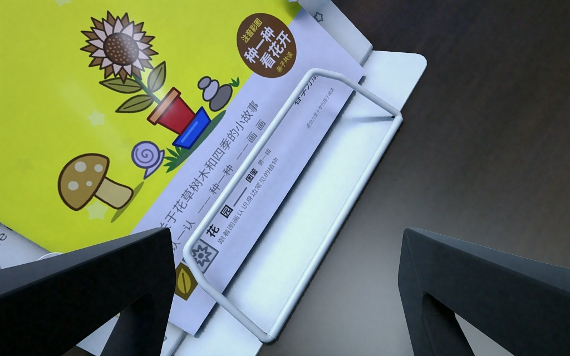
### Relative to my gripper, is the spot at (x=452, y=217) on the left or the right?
right

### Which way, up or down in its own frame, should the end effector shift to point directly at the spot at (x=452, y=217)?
down

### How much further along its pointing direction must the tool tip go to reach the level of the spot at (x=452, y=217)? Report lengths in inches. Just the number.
2.7

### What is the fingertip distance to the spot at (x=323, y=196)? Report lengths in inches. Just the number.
4.3

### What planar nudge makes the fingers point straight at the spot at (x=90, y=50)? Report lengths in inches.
3.1 left, 1.4 up

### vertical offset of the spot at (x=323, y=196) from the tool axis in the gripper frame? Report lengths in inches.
1.3 down

